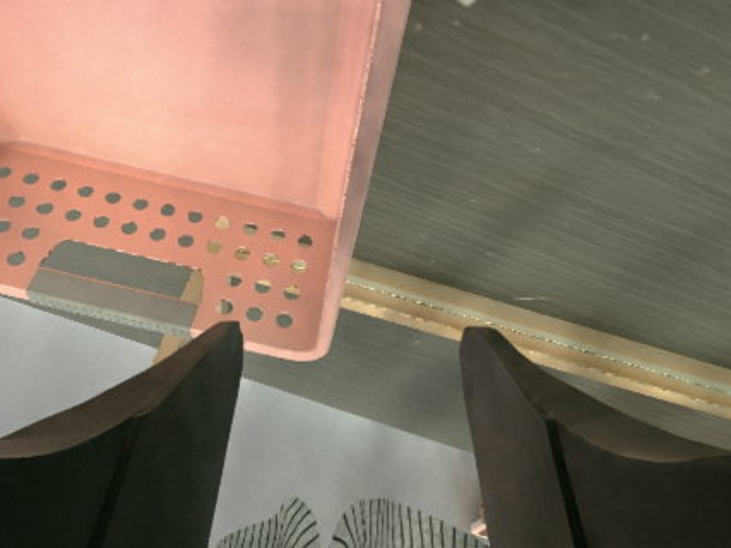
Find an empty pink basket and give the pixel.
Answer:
(47, 71)

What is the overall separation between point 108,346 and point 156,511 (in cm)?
63.7

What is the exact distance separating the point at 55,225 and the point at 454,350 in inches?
13.99

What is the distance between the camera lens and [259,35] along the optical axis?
0.220 metres

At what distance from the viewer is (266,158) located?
275 millimetres

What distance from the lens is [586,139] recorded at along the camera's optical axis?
12.19 inches

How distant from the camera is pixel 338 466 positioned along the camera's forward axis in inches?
27.16

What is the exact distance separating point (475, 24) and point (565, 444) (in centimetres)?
23.7

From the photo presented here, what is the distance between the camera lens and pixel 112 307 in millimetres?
256

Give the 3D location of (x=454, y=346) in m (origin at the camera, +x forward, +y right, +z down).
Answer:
(0.513, 0.081, 0.067)

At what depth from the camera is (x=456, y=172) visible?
1.129 ft

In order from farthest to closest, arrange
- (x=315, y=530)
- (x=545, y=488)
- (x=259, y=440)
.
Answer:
1. (x=259, y=440)
2. (x=315, y=530)
3. (x=545, y=488)

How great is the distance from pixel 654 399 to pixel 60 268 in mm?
578

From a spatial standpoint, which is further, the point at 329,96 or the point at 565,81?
the point at 565,81

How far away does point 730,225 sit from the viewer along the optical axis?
1.120ft

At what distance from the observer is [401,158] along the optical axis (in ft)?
1.124

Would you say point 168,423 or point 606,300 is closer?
point 168,423

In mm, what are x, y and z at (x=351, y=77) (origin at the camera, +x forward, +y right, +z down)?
(224, -6, -79)

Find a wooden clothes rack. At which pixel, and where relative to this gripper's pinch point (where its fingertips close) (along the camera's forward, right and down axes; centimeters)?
[368,293], offset (27.1, 0.6, 0.4)
